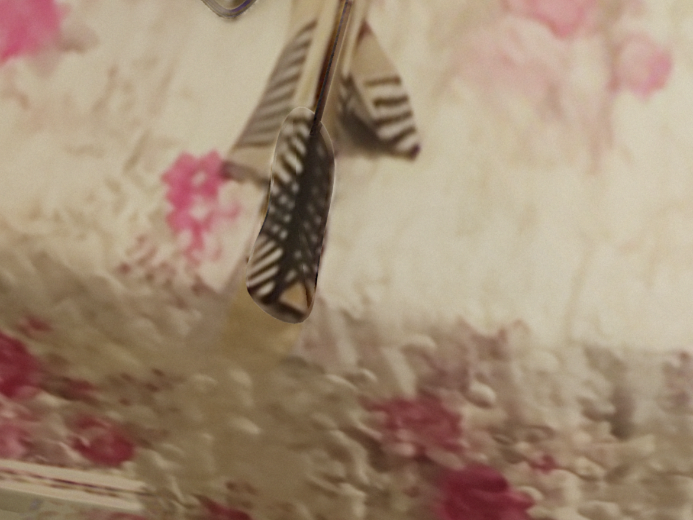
- Now find how far point (79, 399) is from point (134, 241).
a. 204 mm
b. 135 mm
- b
- How far away from the viewer does point (431, 16) sit?
a. 202 mm
b. 1680 mm
c. 830 mm
d. 410 mm
- c
- i need the depth for point (171, 255)
a. 527 mm
b. 745 mm
c. 372 mm
d. 1054 mm
- b
- What's the z-distance of point (79, 399) from the camera?
a. 835 mm
b. 213 mm
c. 107 mm
d. 421 mm
- a
- Distance from camera to point (134, 241): does it exceed 300 mm?
a. No
b. Yes
- b
